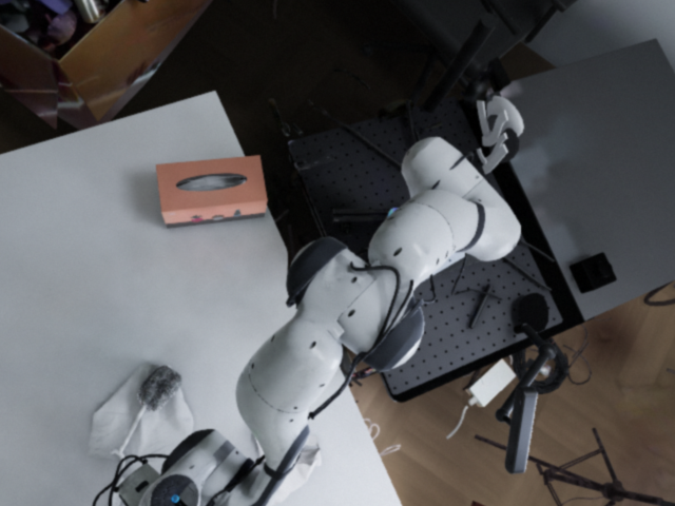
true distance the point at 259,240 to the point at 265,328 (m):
0.22
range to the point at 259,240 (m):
1.42
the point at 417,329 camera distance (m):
0.78
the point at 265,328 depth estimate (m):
1.37
